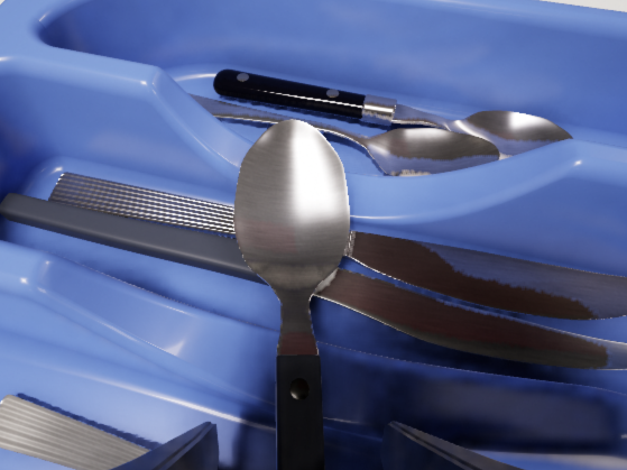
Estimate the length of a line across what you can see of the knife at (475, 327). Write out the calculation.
True span ≈ 1.5 cm
Edges: (469, 353), (480, 309)
Apparent span = √((480 - 469)² + (353 - 309)²) = 45 px
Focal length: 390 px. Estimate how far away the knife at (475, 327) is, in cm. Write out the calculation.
Distance from the camera = focal length · true span / apparent span = 390 · 1.5 / 45 = 13.0 cm
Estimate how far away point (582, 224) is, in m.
0.117
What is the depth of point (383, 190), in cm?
14.3
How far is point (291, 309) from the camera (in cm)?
11.4
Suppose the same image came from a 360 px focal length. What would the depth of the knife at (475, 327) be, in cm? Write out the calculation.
Distance from the camera = focal length · true span / apparent span = 360 · 1.5 / 45 = 12.0 cm
